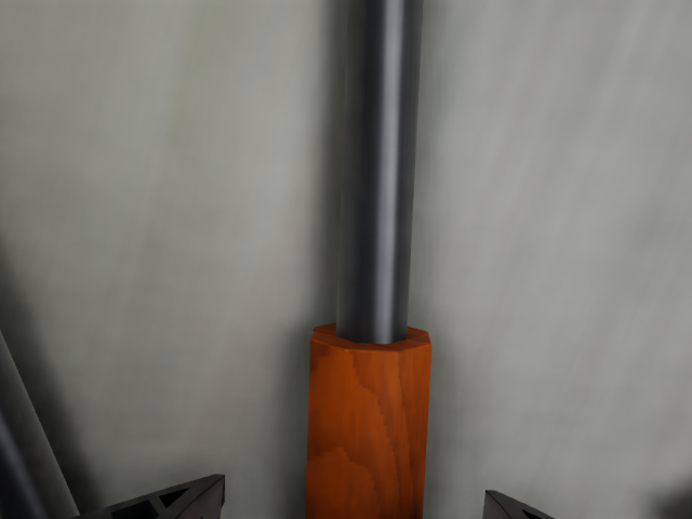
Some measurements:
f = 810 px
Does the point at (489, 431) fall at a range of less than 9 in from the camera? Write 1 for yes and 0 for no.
1
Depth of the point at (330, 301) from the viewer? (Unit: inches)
4.9 in
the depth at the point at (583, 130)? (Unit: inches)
4.7 in
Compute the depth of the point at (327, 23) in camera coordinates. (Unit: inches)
4.6 in
